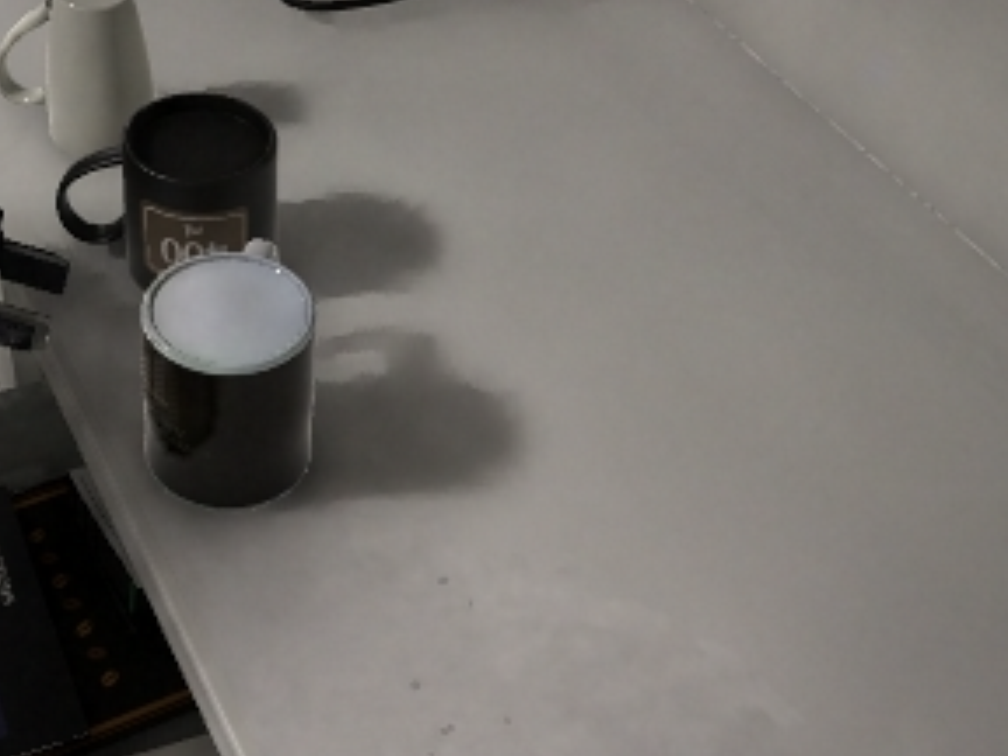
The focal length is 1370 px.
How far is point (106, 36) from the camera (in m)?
0.832
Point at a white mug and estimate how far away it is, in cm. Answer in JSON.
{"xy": [92, 120], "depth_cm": 86.7}
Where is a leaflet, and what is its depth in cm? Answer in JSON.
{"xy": [134, 698], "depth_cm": 85.2}
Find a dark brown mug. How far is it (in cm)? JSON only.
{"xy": [239, 414], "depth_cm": 65.4}
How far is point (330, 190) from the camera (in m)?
0.887
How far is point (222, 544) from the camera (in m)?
0.693
